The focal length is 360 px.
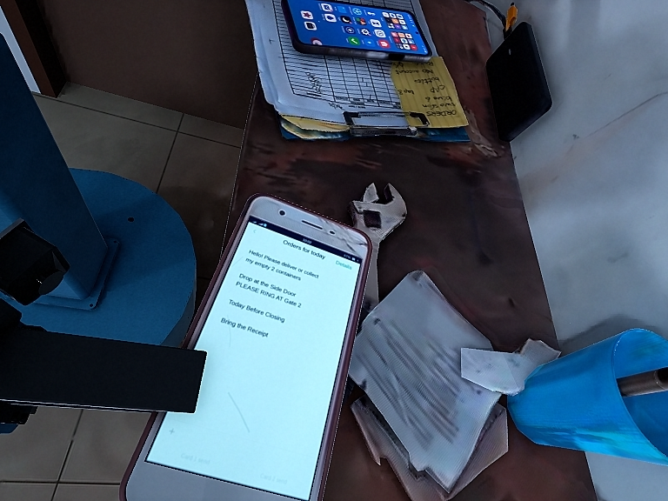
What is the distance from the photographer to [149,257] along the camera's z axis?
2.968ft

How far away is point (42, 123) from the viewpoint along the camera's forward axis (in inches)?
19.89

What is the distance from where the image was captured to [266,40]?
36.7 cm

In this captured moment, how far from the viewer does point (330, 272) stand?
0.196m

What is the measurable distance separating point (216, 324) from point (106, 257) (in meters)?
0.848

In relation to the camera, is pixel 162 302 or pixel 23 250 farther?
pixel 162 302

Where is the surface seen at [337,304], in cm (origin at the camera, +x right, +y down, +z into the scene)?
(0.2, 2.8, 18.9)

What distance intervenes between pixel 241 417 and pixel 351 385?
0.100m

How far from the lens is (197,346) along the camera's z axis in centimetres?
15.9

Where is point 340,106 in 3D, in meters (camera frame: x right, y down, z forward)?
(0.006, -0.142, 0.359)

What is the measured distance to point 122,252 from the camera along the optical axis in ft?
2.915

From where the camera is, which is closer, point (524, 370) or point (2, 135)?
point (524, 370)

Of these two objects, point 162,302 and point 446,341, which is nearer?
point 446,341

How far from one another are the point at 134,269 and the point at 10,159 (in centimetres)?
46.2

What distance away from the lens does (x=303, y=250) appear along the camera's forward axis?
7.74 inches

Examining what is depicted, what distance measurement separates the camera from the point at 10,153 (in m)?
0.451
